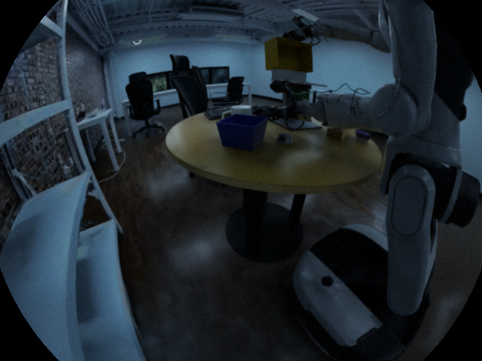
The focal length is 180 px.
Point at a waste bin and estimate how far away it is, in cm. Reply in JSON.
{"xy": [251, 130], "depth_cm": 49.1}
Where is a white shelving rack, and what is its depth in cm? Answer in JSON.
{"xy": [74, 264], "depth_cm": 35.7}
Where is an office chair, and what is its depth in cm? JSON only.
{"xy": [192, 101], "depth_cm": 153.1}
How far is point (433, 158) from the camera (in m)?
0.217
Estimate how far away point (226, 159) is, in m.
0.496
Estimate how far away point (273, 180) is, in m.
0.406
